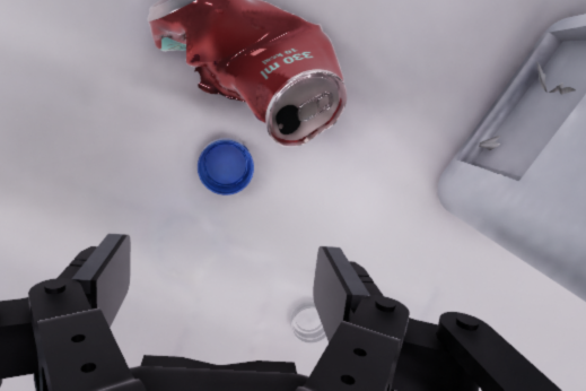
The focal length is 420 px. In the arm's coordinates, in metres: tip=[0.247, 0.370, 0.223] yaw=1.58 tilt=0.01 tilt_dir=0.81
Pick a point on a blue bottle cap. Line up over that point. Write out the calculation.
Blue bottle cap: at (221, 173)
Going straight down, the gripper lands at: (227, 167)
Offset right in the picture: about -0.003 m
Offset up in the picture: about -0.005 m
Picture right, in the arm's axes = (cos(yaw), sin(yaw)) = (cos(1.58), sin(1.58)) = (-0.009, 1.000)
Picture up, in the arm's axes = (-sin(yaw), cos(yaw)) = (-1.000, -0.009)
Move = offset right * picture right + offset up * picture up = -0.003 * (-0.009, 1.000) + (-0.005) * (-1.000, -0.009) = (0.005, -0.003) m
Target = tip + move = (0.247, 0.370) + (0.005, -0.003) = (0.252, 0.367) m
Distance to move = sqrt(0.005^2 + (-0.003)^2) = 0.006 m
Already lined up (within 0.02 m)? 0.006 < 0.02, so yes
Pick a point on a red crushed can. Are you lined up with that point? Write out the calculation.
Red crushed can: at (278, 90)
Going straight down, the gripper lands at: (227, 167)
Offset right in the picture: about 0.026 m
Offset up in the picture: about 0.059 m
Picture right, in the arm's axes = (cos(yaw), sin(yaw)) = (cos(1.58), sin(1.58)) = (-0.009, 1.000)
Picture up, in the arm's axes = (-sin(yaw), cos(yaw)) = (-1.000, -0.009)
Move = offset right * picture right + offset up * picture up = 0.026 * (-0.009, 1.000) + 0.059 * (-1.000, -0.009) = (-0.059, 0.025) m
Target = tip + move = (0.247, 0.370) + (-0.059, 0.025) = (0.188, 0.395) m
Distance to move = sqrt((-0.059)^2 + 0.025^2) = 0.064 m
Lined up (within 0.02 m)? 0.064 >= 0.02, so no
